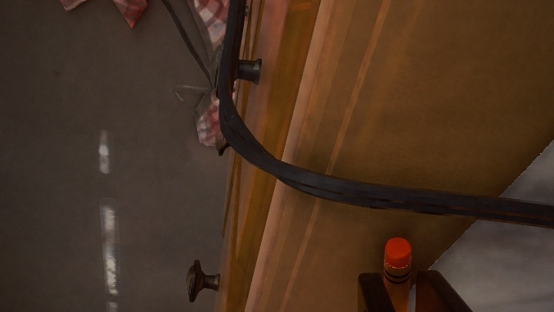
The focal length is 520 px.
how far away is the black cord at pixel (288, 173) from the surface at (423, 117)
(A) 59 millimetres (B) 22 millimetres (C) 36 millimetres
(C) 36 millimetres

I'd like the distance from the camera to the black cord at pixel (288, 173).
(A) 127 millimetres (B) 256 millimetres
(A) 127 millimetres

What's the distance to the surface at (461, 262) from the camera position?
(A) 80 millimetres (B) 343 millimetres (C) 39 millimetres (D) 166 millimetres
(D) 166 millimetres

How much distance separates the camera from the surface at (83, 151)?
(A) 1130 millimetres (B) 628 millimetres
(A) 1130 millimetres

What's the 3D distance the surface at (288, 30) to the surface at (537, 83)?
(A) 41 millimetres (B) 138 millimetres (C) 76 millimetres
(C) 76 millimetres

